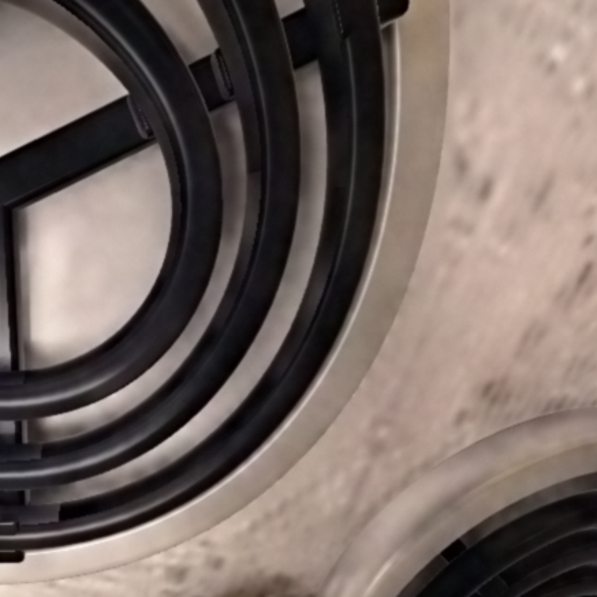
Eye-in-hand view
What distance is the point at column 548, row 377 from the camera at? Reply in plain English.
That's 4.4 inches.
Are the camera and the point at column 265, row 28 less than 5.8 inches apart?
yes
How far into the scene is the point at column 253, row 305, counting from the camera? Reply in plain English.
I'd estimate 2.4 inches.
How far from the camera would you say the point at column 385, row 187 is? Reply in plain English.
It's 3.0 inches away.
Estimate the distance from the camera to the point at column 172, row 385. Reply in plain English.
It's about 2.4 inches away.
